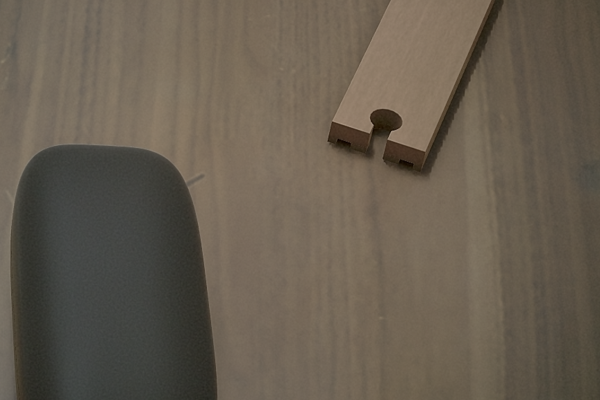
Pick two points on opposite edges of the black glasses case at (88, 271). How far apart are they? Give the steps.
Actual size: about 6.8 cm
Endpoints: (10, 271), (204, 271)
Size in the image = 204 - 10 = 194 px
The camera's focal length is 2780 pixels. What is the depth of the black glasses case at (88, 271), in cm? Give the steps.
Depth = focal length * actual size / size in the image = 2780 * 6.8 / 194 = 97.4 cm
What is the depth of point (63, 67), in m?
1.107
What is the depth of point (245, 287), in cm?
103.1
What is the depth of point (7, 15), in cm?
112.6
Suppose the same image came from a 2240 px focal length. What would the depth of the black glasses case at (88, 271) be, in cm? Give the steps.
Depth = focal length * actual size / size in the image = 2240 * 6.8 / 194 = 78.5 cm
